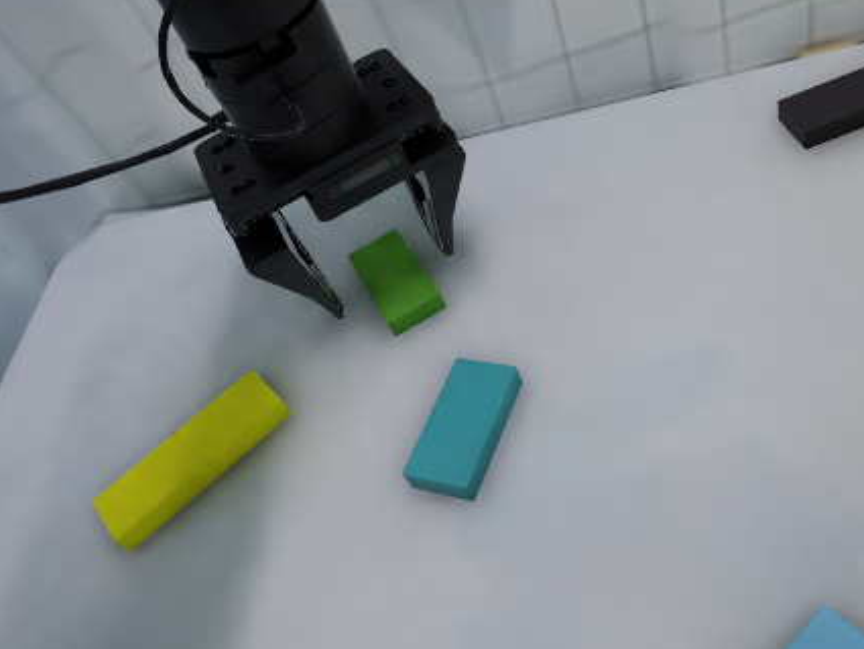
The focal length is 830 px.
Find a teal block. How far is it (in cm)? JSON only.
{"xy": [460, 444], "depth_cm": 35.2}
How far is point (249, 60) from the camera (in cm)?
30.9
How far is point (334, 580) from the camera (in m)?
0.34
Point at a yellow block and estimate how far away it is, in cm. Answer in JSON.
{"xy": [169, 487], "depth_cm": 38.3}
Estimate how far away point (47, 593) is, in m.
0.38
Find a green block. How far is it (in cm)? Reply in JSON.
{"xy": [391, 285], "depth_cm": 42.8}
